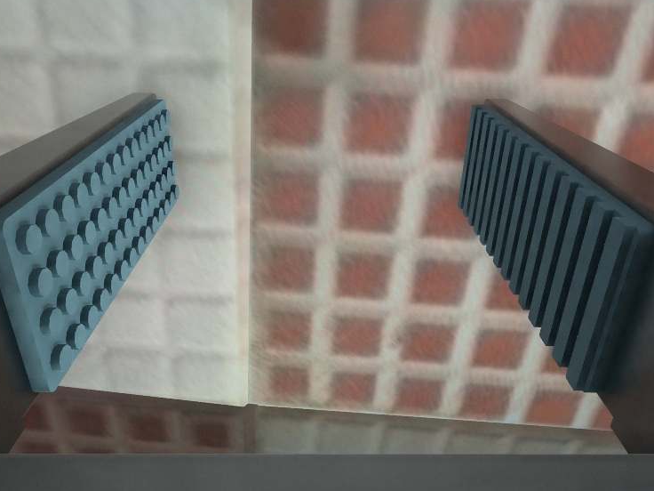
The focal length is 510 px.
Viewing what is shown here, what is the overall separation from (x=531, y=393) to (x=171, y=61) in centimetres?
14.1

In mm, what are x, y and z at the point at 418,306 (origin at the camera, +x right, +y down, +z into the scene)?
(27, 18, 148)

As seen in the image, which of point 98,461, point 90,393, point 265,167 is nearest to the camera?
point 98,461

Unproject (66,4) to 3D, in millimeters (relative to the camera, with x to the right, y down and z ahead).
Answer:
(-58, -53, 114)

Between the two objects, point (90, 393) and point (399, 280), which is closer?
point (399, 280)

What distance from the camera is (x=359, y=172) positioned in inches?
5.10

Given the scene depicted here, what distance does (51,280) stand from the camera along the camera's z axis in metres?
0.057

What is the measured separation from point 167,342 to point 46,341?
10.5cm

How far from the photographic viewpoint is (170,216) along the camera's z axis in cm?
13.8

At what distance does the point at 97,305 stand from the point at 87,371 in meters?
0.113

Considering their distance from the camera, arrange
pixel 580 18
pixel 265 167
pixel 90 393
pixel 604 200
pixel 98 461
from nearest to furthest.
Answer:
pixel 98 461
pixel 604 200
pixel 580 18
pixel 265 167
pixel 90 393

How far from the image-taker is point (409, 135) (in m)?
0.124

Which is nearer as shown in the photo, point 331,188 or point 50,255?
point 50,255

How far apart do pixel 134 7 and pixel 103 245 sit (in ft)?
0.221

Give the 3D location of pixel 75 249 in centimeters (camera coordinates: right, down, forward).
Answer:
(-3.1, 0.0, 6.3)

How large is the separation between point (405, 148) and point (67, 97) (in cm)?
8.3

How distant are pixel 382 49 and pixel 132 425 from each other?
0.480 feet

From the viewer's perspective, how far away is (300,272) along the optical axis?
0.145 metres

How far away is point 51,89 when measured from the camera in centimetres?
12.3

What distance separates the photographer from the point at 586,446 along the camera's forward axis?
16.9 cm

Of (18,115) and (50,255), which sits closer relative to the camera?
(50,255)

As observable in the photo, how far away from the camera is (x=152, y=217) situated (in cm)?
9.3

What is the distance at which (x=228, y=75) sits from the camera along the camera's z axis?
119mm
